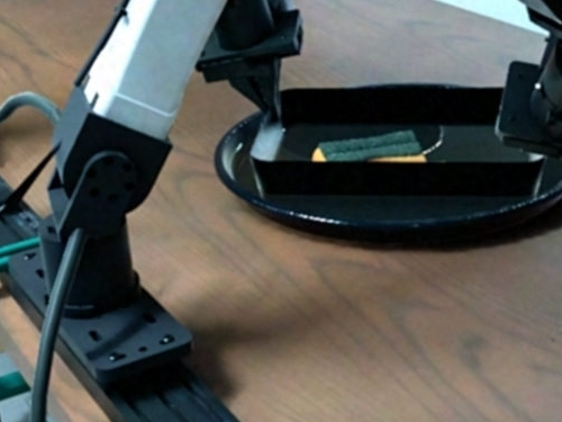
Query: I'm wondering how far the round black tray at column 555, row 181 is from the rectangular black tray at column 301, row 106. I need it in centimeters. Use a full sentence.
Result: The distance from the rectangular black tray at column 301, row 106 to the round black tray at column 555, row 181 is 28.5 centimetres.
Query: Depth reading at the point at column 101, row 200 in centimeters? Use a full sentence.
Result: From the lens, the point at column 101, row 200 is about 76.3 centimetres away.
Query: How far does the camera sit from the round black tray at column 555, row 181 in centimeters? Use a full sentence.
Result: The distance from the camera to the round black tray at column 555, row 181 is 104.5 centimetres.
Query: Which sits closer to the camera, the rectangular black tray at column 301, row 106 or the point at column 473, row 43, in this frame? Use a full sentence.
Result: In the comparison between the rectangular black tray at column 301, row 106 and the point at column 473, row 43, the closer to the camera is the rectangular black tray at column 301, row 106.
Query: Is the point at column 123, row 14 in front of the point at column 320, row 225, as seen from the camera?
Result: yes
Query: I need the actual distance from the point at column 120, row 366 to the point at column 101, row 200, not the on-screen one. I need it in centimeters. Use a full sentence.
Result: Taking depth into account, the point at column 120, row 366 and the point at column 101, row 200 are 10.9 centimetres apart.
